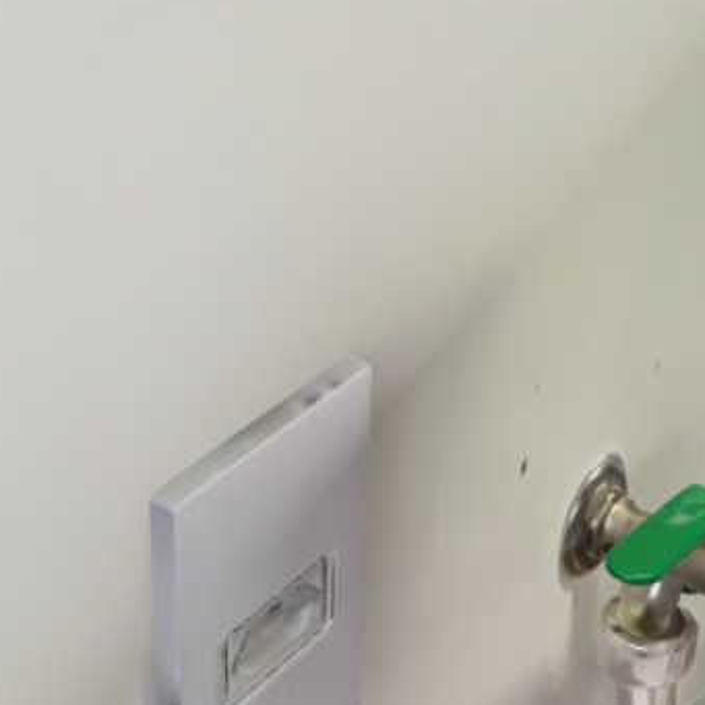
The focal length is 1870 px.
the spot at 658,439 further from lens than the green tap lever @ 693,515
Yes.
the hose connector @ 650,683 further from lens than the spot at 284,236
Yes.
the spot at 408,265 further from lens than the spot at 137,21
Yes.
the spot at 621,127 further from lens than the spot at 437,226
Yes.
